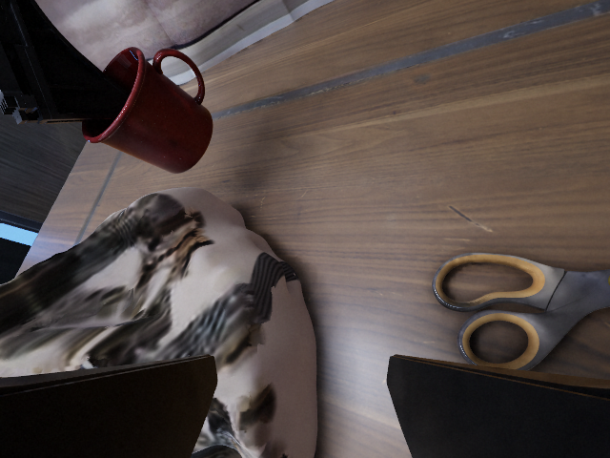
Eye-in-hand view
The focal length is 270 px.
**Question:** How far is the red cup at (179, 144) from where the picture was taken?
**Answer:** 10.0 in.

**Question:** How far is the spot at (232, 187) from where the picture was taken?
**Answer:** 14.9 in.

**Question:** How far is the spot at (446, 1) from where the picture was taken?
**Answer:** 12.7 in.

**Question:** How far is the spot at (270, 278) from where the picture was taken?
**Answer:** 8.9 in.

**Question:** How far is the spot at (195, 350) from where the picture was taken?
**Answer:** 7.1 in.

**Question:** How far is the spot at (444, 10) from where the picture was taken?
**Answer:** 12.6 in.

